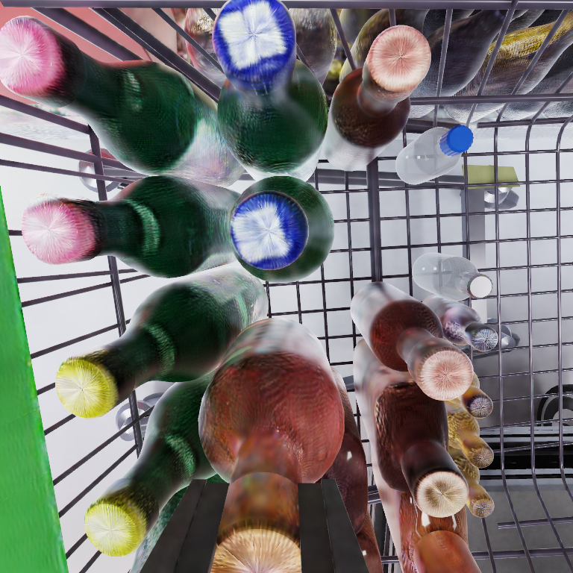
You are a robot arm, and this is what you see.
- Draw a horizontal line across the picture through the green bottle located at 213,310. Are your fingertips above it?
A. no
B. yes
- A.
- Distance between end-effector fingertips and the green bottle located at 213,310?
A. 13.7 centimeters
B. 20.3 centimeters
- A.
